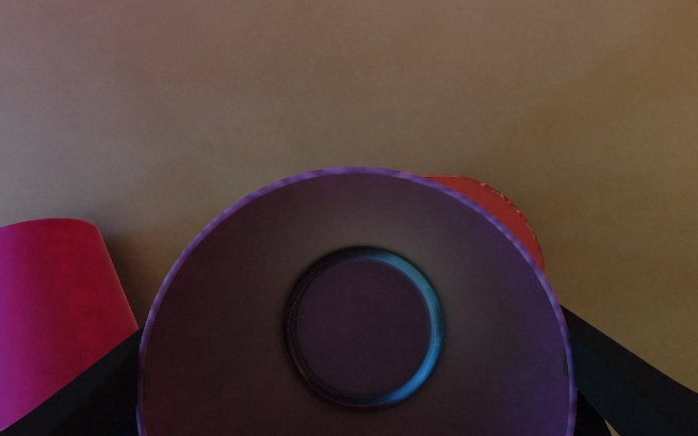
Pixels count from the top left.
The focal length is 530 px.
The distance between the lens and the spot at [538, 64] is 289 mm.
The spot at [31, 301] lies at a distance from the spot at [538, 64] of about 273 mm.
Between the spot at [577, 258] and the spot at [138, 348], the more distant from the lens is the spot at [577, 258].
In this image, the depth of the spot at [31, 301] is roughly 224 mm.
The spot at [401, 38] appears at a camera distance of 292 mm.
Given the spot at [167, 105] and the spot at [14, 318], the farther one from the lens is the spot at [167, 105].
